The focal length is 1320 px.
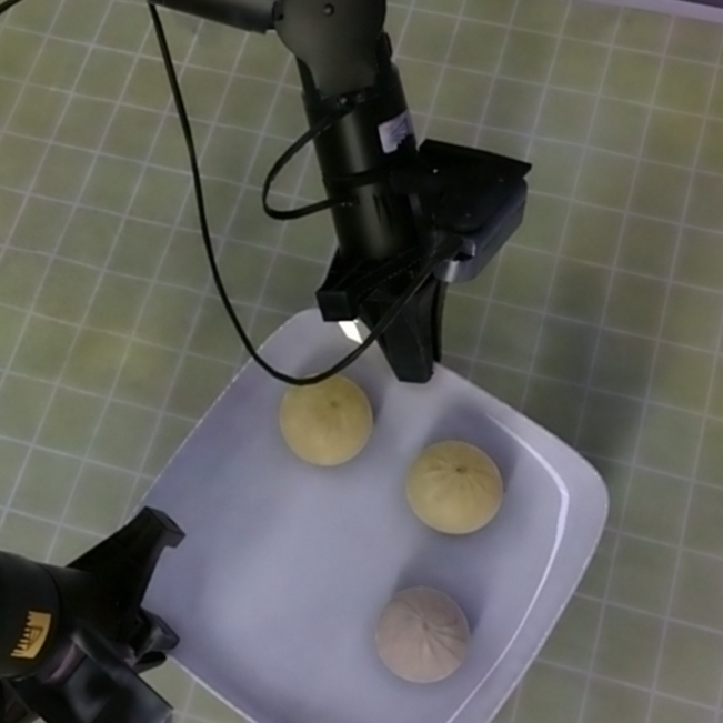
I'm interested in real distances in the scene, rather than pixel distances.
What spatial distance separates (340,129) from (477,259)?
110 millimetres

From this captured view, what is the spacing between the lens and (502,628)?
75.5 centimetres

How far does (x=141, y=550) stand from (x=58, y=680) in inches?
3.17

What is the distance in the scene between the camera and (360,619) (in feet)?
2.483

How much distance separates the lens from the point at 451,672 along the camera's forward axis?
0.728 metres

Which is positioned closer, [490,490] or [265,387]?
[490,490]

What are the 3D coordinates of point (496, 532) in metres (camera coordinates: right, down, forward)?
(0.079, 0.100, 0.777)

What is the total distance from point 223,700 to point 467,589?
0.501ft

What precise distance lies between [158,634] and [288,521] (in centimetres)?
12.5

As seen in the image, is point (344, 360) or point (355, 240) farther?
point (355, 240)

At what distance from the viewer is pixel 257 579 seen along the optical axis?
0.767m

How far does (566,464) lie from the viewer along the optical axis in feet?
2.557

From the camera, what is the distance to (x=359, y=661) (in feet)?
2.453

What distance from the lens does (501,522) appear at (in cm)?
78.0

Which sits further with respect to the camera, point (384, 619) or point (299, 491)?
point (299, 491)

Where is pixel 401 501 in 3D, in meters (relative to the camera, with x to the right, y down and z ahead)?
(0.023, 0.083, 0.784)

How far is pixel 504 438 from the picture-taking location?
797 mm
